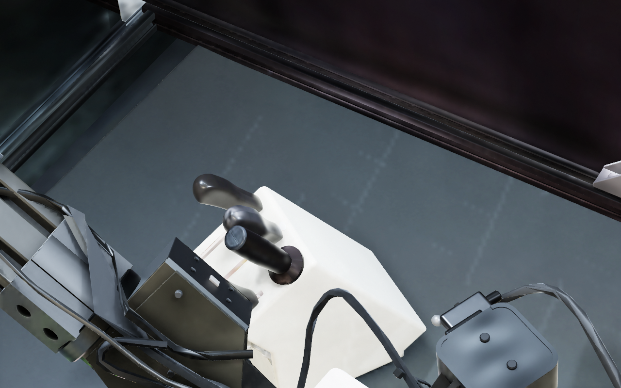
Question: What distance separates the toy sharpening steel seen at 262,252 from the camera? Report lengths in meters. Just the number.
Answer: 0.748

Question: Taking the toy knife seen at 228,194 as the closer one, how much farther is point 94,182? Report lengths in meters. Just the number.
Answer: 0.225

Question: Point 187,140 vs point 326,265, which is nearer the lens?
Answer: point 326,265

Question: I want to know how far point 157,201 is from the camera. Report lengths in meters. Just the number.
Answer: 0.991

